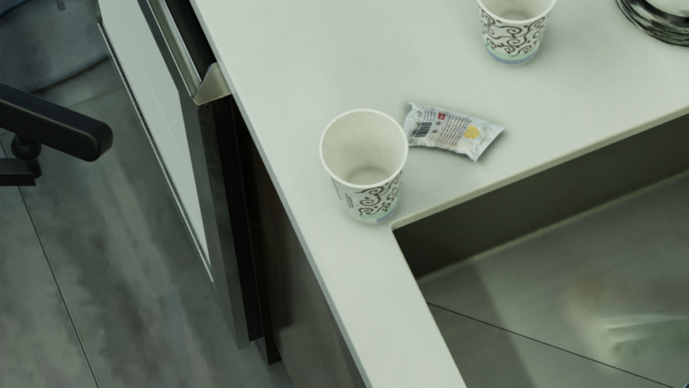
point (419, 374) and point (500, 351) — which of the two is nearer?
point (419, 374)

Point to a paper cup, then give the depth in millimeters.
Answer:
[358, 172], 2333 millimeters

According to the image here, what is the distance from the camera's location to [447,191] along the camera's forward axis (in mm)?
2334

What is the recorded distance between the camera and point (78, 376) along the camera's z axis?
3.18 m

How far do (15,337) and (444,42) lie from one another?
1.05m

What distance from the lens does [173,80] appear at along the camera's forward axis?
8.375 feet

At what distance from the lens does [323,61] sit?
7.882ft

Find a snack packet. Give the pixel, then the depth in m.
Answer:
(433,122), 2.356 m

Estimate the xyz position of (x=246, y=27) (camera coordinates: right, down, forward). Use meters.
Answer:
(-0.106, -0.180, 2.422)

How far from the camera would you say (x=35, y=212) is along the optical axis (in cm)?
329.1

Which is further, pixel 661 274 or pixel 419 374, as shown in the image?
pixel 661 274

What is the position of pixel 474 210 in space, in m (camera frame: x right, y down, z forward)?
(0.139, 0.018, 2.386)

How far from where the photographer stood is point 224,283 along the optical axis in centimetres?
290.4

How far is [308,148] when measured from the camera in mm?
2358

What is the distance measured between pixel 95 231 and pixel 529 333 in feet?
3.30

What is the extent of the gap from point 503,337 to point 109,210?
1.00m

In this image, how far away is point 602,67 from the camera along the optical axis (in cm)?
239.4

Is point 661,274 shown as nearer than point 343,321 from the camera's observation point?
No

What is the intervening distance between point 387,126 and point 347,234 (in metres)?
0.13
